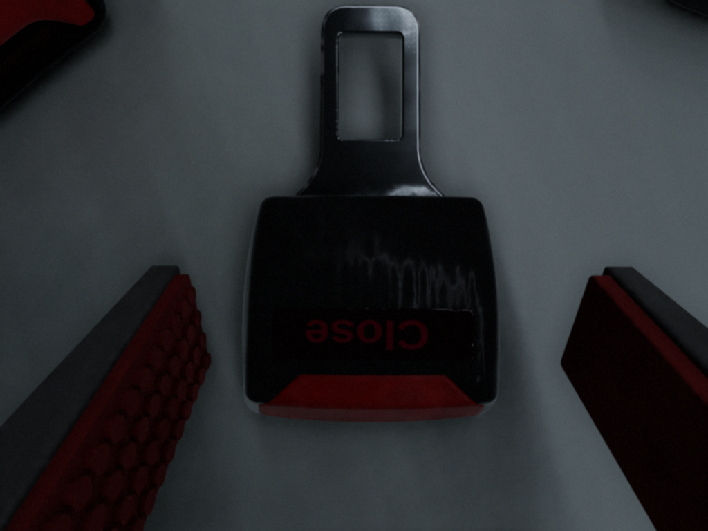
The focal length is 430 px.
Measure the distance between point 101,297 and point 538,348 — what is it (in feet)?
0.358

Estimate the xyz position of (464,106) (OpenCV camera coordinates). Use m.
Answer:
(0.027, -0.040, 0.106)

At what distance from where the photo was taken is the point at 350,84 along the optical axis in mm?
106

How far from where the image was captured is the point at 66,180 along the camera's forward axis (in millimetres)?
105

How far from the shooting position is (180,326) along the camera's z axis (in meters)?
0.071

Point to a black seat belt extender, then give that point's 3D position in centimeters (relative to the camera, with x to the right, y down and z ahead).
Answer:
(366, 334), at (0.2, 1.2, 7.6)

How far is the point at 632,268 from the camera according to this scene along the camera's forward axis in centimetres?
7.4

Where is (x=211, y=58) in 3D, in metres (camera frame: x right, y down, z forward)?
(-0.035, -0.051, 0.105)

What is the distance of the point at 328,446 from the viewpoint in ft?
0.347

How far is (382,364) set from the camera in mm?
77

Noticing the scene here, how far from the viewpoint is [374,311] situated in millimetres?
76

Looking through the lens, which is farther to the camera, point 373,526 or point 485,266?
point 373,526

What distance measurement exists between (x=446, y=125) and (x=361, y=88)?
23 mm

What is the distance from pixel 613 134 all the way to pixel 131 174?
120 millimetres

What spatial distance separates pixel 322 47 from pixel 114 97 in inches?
2.15

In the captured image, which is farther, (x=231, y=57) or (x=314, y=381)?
(x=231, y=57)

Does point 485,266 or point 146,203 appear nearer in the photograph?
point 485,266

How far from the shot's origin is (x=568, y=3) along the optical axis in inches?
4.17
